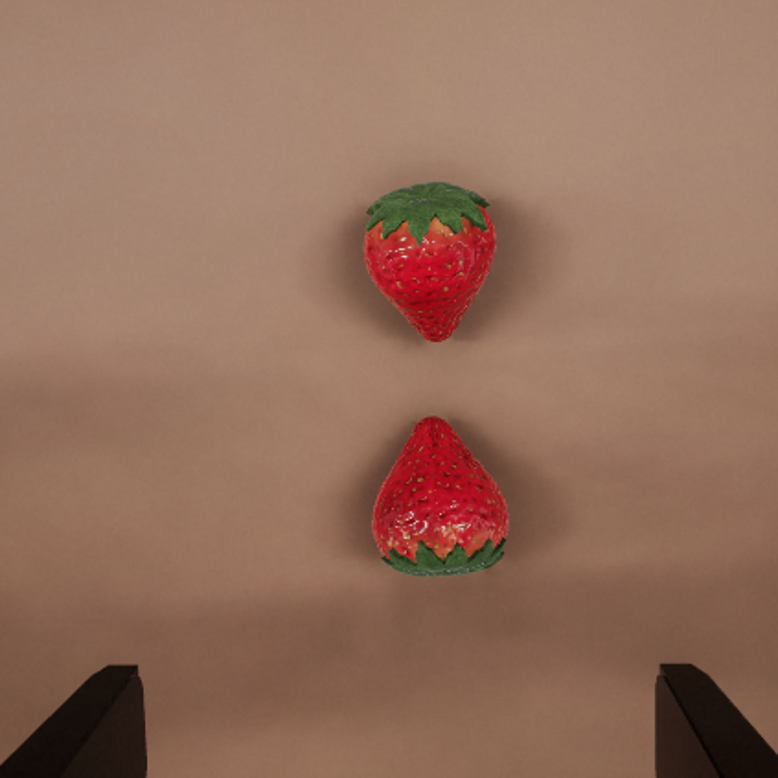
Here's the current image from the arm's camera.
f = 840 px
Query: pointing at the red strawberry located at (442, 508): required horizontal and vertical move
(in centimetres)
Result: 0.8 cm to the right, then 2.2 cm up
Query: Gripper needs to go left or right to reach the surface at (46, 344)?
Result: left
Query: How far is the red strawberry located at (442, 508) in front of your fingers, counting only the direction they point, in centimetres?
Result: 4.1 cm
Query: State whether the surface at (194, 670) appears left or right of the gripper.
Result: left
Query: find the forward offset of the surface at (194, 670) from the fingertips along the approach axis
(in centimetres)
Result: 7.4 cm
Query: How far must you still advance to be level with the surface at (46, 344), in centimetres?
Result: 6.9 cm
